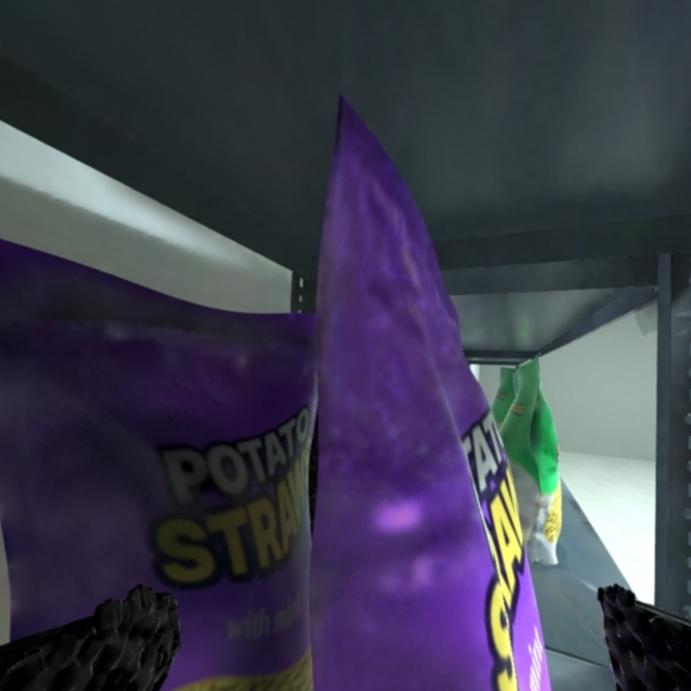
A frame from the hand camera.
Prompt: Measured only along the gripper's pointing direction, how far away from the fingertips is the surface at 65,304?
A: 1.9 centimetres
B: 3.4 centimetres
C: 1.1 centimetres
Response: B

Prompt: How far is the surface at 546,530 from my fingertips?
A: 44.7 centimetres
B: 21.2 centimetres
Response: A

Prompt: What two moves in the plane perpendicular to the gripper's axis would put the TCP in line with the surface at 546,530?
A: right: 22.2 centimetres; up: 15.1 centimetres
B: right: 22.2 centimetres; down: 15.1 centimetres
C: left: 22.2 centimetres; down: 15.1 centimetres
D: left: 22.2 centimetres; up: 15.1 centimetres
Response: B

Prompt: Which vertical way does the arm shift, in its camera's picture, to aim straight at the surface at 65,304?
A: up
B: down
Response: A

